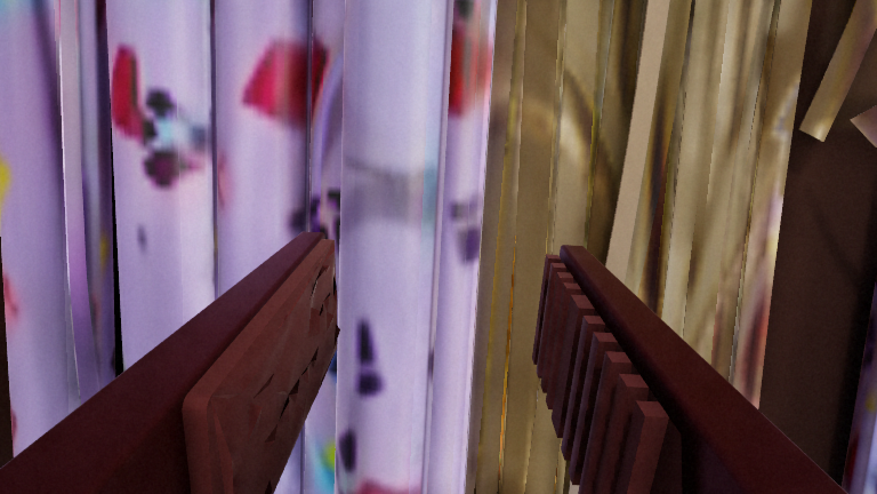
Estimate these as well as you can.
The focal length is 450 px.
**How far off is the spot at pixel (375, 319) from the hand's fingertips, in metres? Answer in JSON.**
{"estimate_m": 0.040}

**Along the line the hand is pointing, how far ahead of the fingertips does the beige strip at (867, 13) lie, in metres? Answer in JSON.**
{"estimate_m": 0.100}

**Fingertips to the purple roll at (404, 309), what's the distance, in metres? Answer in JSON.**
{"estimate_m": 0.037}

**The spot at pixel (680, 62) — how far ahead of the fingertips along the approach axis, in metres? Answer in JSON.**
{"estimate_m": 0.093}

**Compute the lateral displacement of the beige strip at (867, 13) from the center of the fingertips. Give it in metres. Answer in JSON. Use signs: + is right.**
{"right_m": 0.143}

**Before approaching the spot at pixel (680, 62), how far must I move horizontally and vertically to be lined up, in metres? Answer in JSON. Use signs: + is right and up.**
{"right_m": 0.079, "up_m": 0.045}

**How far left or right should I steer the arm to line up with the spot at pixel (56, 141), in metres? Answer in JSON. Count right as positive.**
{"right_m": -0.111}

